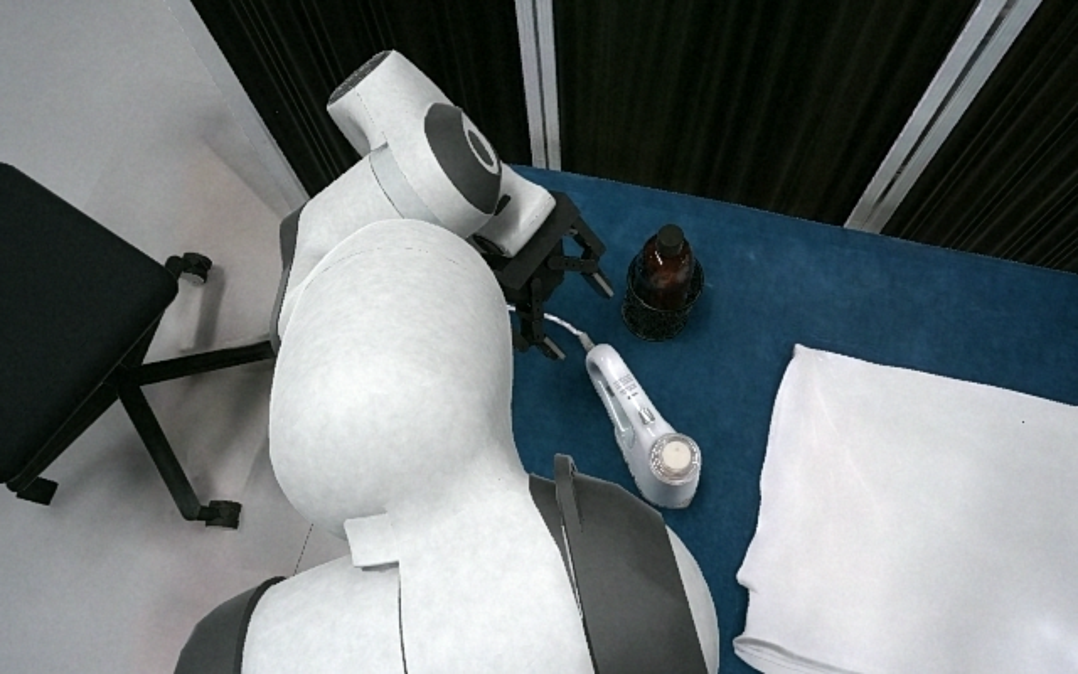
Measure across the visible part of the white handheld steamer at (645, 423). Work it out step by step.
Real size ≈ 21.1 cm
Opposite edges: (606, 344), (687, 506)
Size in pixels = √((687 − 606)² + (506 − 344)²) = 181 px
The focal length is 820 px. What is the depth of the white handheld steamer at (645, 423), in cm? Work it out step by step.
Distance = focal length × real size / size in pixels = 820 × 21.1 / 181 = 95.6 cm
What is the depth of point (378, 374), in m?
0.304
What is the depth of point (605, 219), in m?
1.102
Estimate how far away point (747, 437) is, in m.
0.987
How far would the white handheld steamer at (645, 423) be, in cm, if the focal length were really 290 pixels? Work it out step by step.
Distance = focal length × real size / size in pixels = 290 × 21.1 / 181 = 33.8 cm
